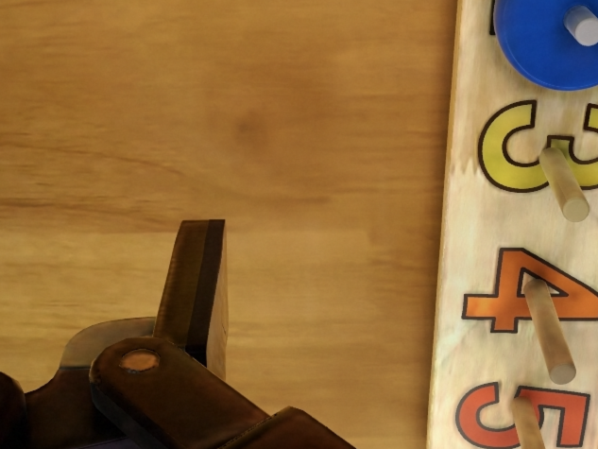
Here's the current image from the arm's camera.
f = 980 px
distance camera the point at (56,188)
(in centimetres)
Its depth is about 28.7 cm.
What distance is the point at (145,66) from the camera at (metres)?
Somewhere near 0.270 m.
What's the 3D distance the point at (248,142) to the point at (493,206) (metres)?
Close to 0.071 m.
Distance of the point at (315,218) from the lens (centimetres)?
29.0 cm or so.
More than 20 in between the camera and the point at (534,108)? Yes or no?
No.
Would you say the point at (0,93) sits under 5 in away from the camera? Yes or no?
No.
